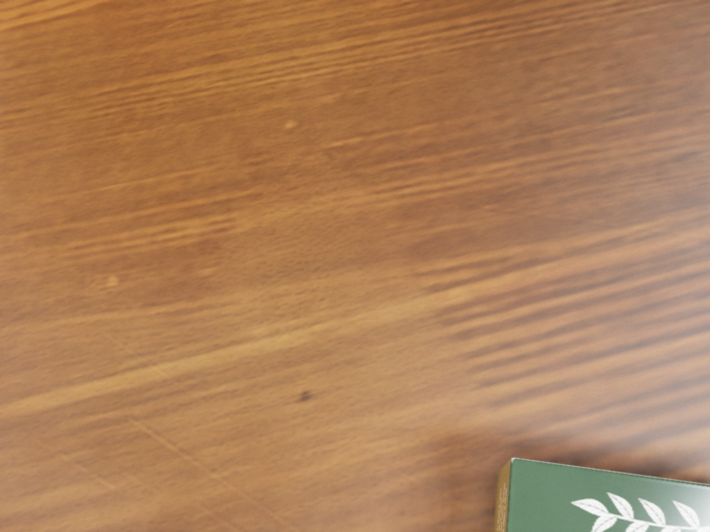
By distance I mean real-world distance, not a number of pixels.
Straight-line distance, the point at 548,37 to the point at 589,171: five centimetres.
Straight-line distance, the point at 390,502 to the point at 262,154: ten centimetres.
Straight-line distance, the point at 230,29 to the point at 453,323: twelve centimetres.
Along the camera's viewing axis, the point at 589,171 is twenty-two centimetres out.
